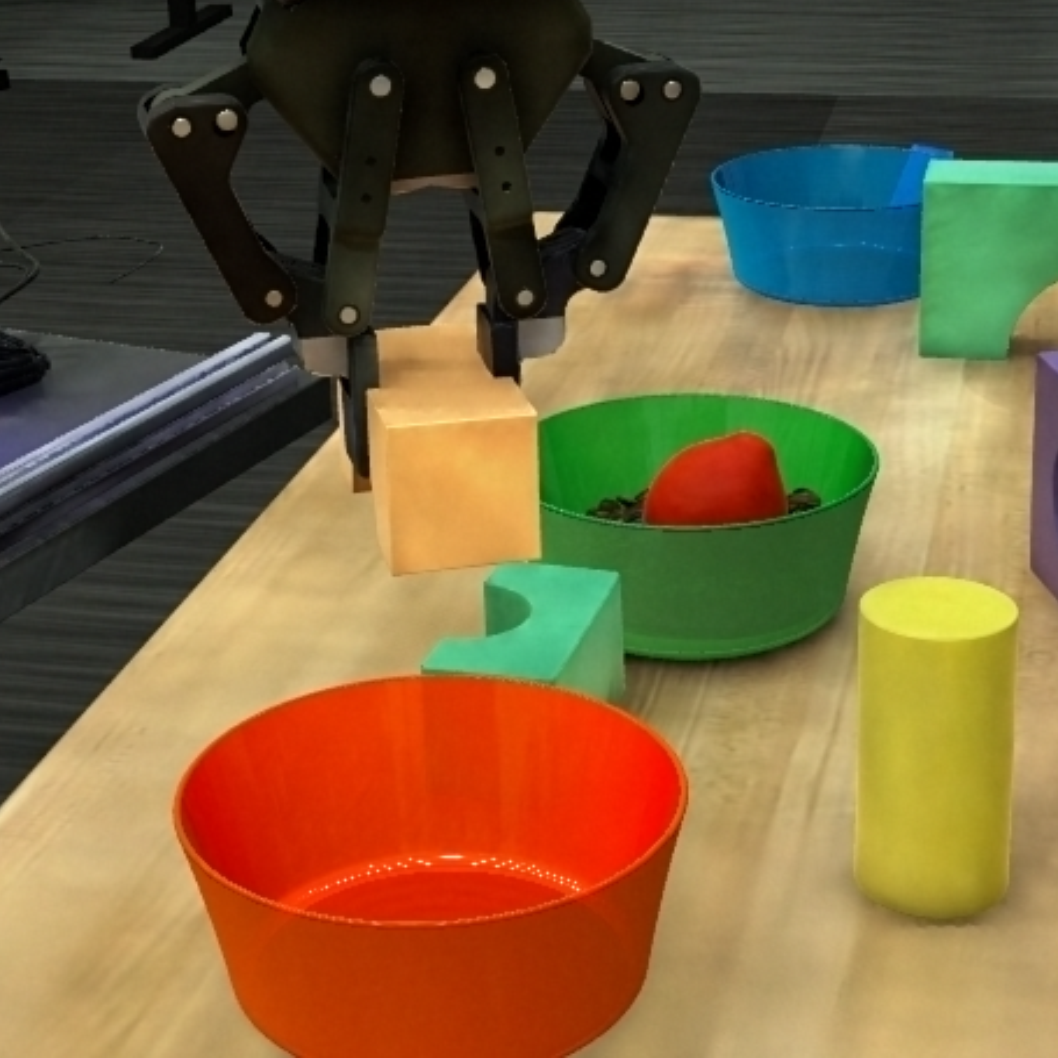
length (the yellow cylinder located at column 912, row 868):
8.3 centimeters
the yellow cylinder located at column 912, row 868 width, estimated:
3.7 centimeters
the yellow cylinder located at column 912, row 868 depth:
58.2 centimeters
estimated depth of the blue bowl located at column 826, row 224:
103.9 centimeters
